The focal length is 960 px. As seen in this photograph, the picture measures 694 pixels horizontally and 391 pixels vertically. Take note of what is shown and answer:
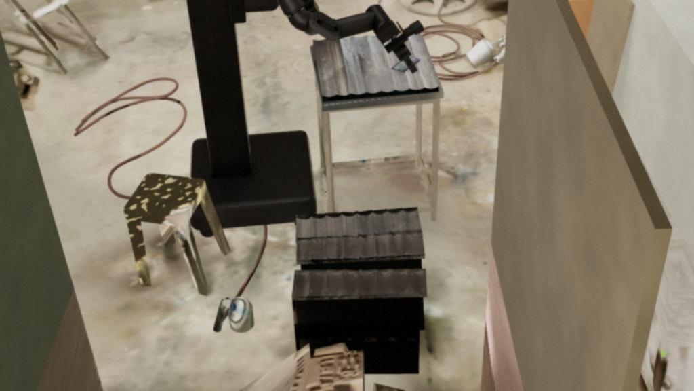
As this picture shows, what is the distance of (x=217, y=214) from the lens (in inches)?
166.33

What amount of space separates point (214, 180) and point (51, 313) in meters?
1.658

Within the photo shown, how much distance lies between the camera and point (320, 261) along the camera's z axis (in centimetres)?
363.3

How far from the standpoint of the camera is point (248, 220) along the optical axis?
426.5 cm

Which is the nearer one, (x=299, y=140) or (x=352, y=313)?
(x=352, y=313)

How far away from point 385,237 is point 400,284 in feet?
0.868

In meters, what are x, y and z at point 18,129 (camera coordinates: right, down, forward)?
(-0.869, -0.175, 2.544)

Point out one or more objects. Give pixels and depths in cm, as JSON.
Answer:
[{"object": "silver spray gun", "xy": [234, 308], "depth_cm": 384.0}, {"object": "beige frame stand", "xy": [325, 140], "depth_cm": 409.2}, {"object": "black box", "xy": [389, 224], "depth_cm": 375.1}, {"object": "white cylinder", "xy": [479, 50], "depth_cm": 540.4}, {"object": "spattered stool", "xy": [158, 198], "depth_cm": 394.2}]

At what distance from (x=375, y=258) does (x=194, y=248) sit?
0.810 meters

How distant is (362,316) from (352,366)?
274mm

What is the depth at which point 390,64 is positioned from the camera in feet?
13.521

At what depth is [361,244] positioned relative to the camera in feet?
12.087

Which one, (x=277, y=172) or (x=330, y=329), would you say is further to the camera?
(x=277, y=172)

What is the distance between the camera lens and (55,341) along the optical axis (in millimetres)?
2807

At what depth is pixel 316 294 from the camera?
3500mm

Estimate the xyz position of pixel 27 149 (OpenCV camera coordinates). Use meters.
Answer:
(-0.866, -0.124, 2.605)

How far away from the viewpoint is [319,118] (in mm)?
4514
